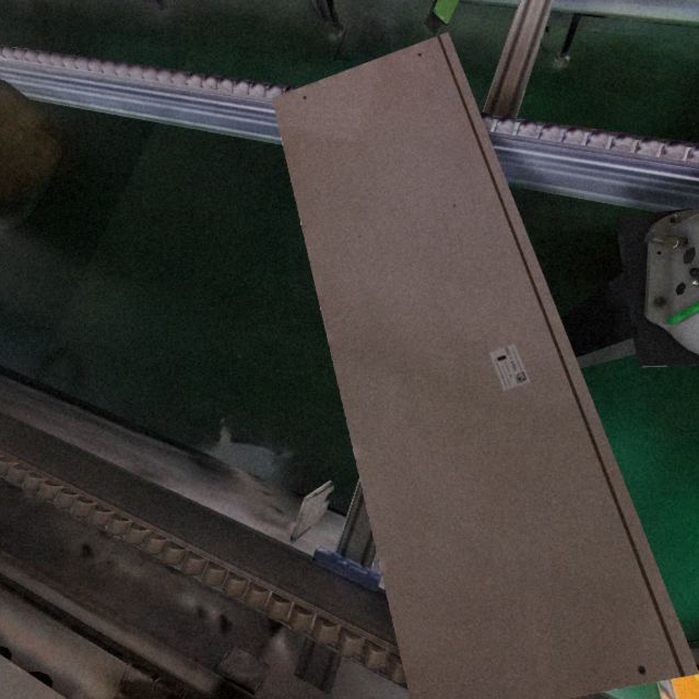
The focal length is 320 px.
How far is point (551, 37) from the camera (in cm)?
164.6
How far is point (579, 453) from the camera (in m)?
0.442
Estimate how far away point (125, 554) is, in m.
0.723
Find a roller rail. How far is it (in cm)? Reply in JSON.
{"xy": [197, 533], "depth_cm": 55.8}
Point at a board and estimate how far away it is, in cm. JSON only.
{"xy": [540, 573], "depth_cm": 42.4}
